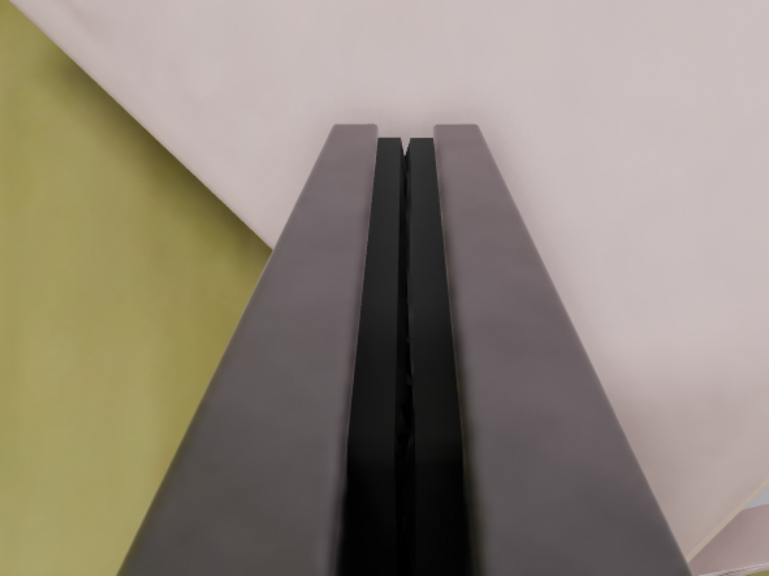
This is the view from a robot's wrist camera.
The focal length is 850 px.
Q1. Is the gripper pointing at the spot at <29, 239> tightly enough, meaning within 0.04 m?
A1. no

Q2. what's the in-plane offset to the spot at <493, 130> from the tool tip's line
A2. right by 0.008 m, then up by 0.011 m

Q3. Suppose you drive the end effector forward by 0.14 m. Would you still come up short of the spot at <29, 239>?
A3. no

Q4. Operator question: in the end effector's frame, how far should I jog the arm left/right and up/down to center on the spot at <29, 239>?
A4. left by 0.064 m, then down by 0.025 m

